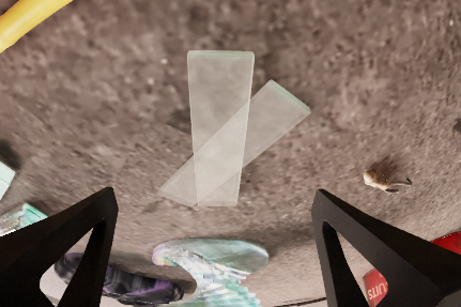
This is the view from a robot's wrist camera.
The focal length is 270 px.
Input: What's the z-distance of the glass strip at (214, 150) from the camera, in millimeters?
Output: Roughly 148 millimeters.
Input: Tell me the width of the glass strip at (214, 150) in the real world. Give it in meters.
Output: Roughly 0.028 meters.
